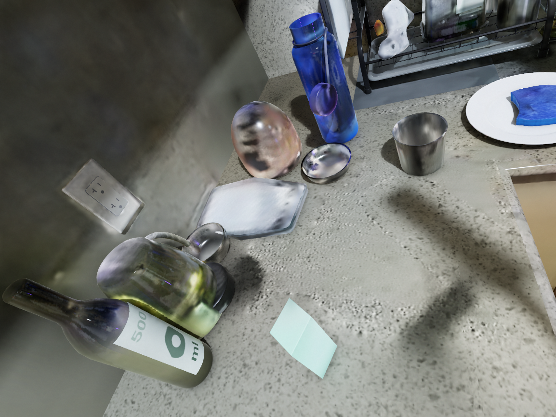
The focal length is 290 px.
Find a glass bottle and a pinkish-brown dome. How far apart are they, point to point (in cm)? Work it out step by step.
Glass bottle: pixel (102, 339), depth ≈ 31.5 cm
Pinkish-brown dome: pixel (279, 152), depth ≈ 64.8 cm
Offset in the image plane ≈ 29.4 cm
Depth offset = 64.8 - 31.5 = 33.3 cm
Total distance = √(offset in the image plane² + depth offset²) = √(29.4² + 33.3²) = 44.4 cm
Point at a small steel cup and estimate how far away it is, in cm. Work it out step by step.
Position in the image: (425, 157)
Edge pixels: (420, 112), (420, 175)
Size in the image = 175 - 112 = 63 px
Physical size ≈ 11.9 cm
Depth = focal length · physical size / size in the image = 290 · 11.9 / 63 = 54.8 cm
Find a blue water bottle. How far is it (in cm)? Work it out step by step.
Position in the image: (337, 119)
Edge pixels: (302, 84), (344, 73)
Size in the image = √((344 - 302)² + (84 - 73)²) = 43 px
Physical size ≈ 9.1 cm
Depth = focal length · physical size / size in the image = 290 · 9.1 / 43 = 61.4 cm
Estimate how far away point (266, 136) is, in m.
0.624
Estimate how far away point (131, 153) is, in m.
0.553
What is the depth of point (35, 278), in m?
0.400
